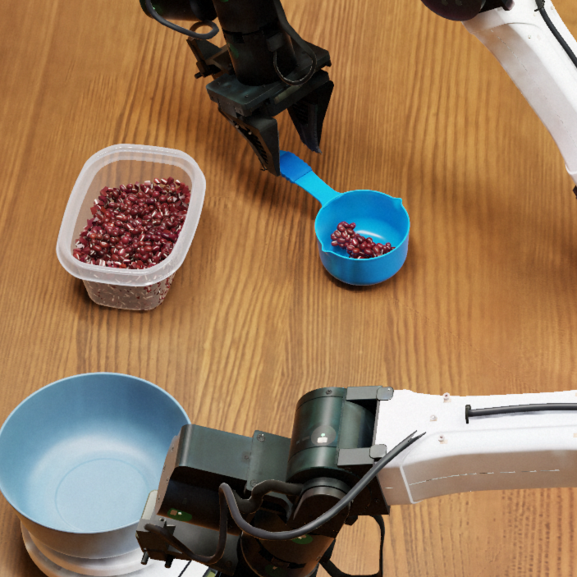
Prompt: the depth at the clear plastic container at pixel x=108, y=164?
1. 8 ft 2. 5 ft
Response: 1. 8 ft

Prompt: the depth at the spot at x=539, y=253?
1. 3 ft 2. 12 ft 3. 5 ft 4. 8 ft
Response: 4. 8 ft

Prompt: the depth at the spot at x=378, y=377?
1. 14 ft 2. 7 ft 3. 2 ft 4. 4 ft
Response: 2. 7 ft

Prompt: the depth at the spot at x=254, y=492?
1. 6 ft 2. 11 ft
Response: 1. 6 ft

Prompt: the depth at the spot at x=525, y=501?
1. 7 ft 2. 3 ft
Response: 1. 7 ft

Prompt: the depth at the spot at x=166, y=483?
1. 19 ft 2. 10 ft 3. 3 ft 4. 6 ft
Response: 4. 6 ft

